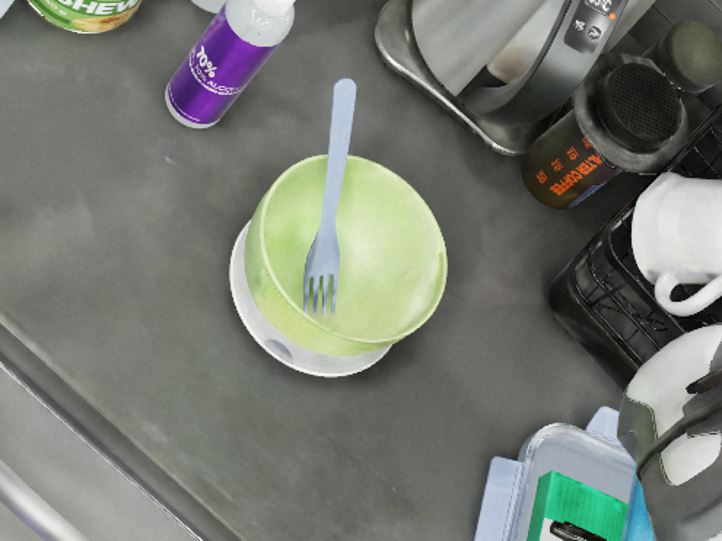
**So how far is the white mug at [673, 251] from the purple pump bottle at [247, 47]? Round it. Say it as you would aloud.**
thirty-seven centimetres

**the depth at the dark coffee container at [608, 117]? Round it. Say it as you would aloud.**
one hundred twenty-two centimetres

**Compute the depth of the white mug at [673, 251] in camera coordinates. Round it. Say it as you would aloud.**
one hundred twenty-four centimetres

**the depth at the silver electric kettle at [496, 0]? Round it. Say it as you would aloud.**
one hundred twenty-two centimetres

